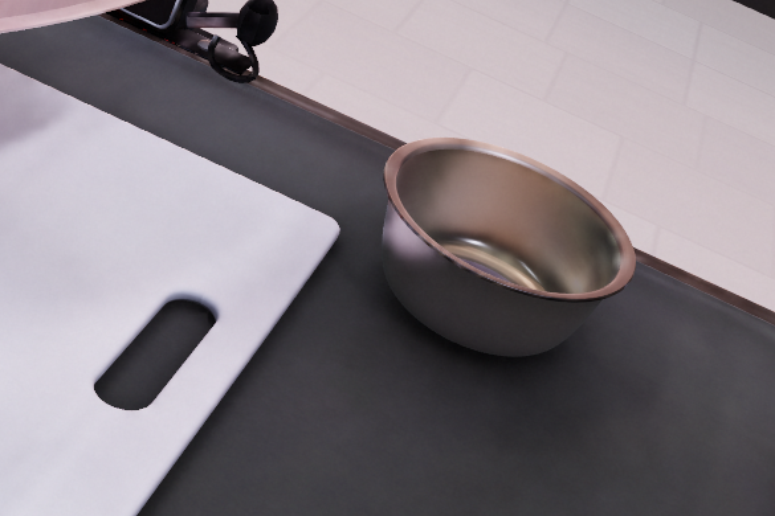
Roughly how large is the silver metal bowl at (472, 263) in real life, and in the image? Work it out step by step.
Real span ≈ 10.0 cm
Edges: (388, 197), (598, 302)
Apparent span = √((598 - 388)² + (302 - 197)²) = 235 px
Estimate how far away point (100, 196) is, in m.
0.578
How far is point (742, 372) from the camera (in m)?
0.662
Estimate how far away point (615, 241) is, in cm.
62.1
